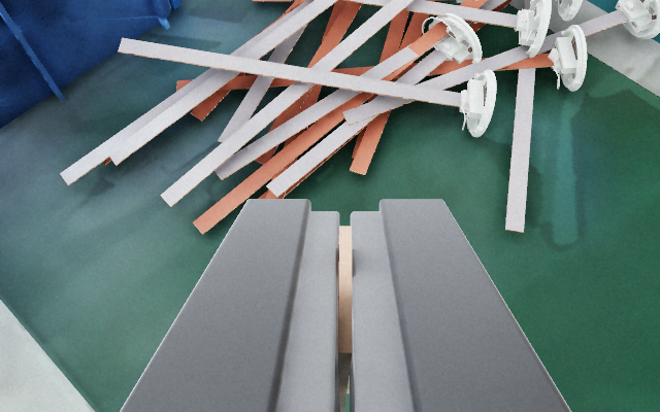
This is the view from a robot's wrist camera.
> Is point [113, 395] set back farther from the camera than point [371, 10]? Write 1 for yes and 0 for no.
0
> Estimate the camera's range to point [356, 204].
15.4 in
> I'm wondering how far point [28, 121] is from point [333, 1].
8.7 in
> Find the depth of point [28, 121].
16.7 in
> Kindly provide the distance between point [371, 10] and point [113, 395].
12.2 in
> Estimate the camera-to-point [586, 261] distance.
14.6 in
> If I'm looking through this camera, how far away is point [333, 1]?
15.7 in
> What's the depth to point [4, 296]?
14.5 in
